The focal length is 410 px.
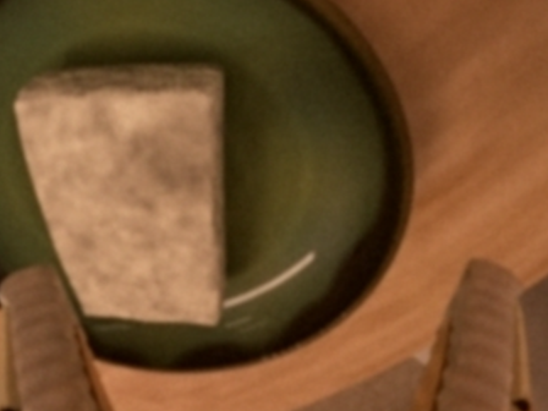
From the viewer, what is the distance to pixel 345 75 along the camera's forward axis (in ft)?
0.41

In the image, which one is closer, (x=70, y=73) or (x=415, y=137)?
(x=70, y=73)

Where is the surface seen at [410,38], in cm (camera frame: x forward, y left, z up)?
(14.8, -5.5, 6.7)

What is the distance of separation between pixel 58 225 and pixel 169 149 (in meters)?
0.06

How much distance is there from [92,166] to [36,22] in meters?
0.06

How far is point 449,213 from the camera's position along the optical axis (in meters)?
0.20

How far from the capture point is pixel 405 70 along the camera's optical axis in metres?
0.16

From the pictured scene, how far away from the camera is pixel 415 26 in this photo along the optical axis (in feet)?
0.47

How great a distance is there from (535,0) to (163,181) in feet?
0.55

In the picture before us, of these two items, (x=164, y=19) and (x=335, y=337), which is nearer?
(x=164, y=19)

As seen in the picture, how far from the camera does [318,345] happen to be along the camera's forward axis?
27.0 cm

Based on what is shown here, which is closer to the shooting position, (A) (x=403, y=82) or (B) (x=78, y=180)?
(B) (x=78, y=180)

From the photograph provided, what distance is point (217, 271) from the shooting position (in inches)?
5.99

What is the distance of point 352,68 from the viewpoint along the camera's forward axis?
0.12 meters

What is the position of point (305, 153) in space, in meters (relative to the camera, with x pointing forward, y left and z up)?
(0.157, -0.012, 0.020)

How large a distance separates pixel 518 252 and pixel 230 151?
189mm

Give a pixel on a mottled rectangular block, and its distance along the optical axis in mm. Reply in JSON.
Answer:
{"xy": [147, 136], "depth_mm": 118}

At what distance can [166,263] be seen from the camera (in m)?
0.15
